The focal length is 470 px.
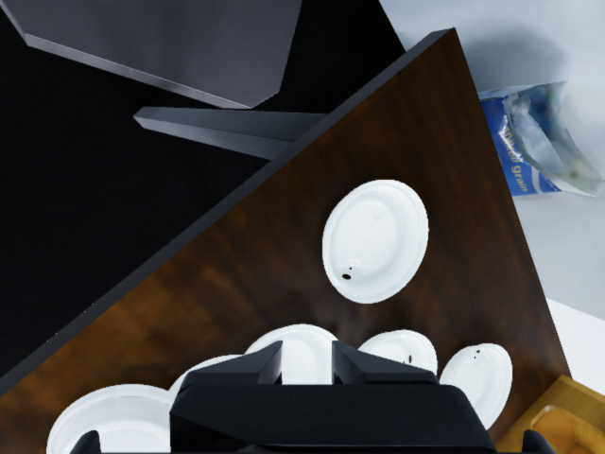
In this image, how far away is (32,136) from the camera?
3.734 ft

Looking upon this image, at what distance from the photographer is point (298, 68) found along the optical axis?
1.427 metres

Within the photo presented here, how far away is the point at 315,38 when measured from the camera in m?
1.431

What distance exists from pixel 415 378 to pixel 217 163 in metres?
1.309

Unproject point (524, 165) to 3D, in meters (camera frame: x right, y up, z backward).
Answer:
(0.580, 0.160, -1.223)

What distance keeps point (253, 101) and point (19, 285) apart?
760 mm

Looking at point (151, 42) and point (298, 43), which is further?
point (298, 43)

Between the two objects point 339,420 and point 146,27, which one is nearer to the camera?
point 339,420

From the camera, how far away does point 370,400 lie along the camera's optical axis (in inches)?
4.30

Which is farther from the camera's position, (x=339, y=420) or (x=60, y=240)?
(x=60, y=240)

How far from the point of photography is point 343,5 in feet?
4.759

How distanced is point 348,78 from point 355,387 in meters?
1.504

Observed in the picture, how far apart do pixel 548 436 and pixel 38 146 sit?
119.8 centimetres

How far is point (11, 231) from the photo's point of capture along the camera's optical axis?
116.3 cm

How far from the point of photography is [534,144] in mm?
1179

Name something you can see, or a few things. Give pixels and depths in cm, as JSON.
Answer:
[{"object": "white cup lid", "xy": [379, 258], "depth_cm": 35.6}]

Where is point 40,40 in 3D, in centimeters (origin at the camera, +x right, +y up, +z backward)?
(-51.7, 36.8, -92.1)

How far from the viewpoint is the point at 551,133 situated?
127.0cm
